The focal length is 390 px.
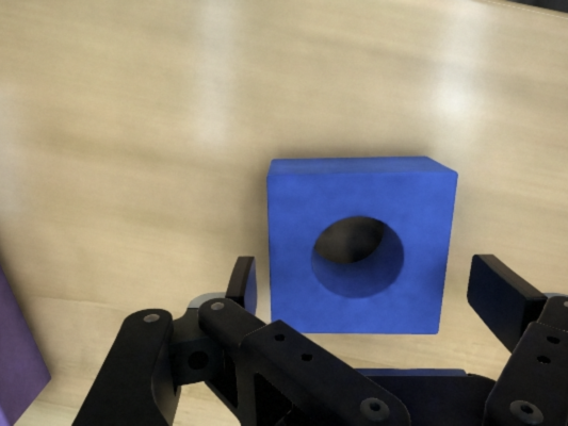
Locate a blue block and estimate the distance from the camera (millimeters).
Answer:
(401,285), 168 millimeters

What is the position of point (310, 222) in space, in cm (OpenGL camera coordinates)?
(1.1, -0.4, -15.9)

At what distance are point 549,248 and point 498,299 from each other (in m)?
0.090

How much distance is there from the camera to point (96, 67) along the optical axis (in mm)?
177

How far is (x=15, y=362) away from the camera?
0.207 metres

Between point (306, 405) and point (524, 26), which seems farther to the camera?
point (524, 26)

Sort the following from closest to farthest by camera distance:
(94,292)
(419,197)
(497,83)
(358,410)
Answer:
(358,410) → (419,197) → (497,83) → (94,292)

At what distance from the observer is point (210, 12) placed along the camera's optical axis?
16.9 centimetres

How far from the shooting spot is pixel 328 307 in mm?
172

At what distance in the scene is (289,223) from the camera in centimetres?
16.0

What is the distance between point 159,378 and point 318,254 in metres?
0.120

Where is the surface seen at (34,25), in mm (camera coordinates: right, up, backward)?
(-114, 86, -172)

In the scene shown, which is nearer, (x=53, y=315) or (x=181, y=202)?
(x=181, y=202)

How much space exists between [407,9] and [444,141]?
61mm

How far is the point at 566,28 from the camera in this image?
0.170m

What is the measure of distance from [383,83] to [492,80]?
48 millimetres

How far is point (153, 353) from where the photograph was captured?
0.093 metres

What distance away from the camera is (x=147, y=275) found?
0.210 metres
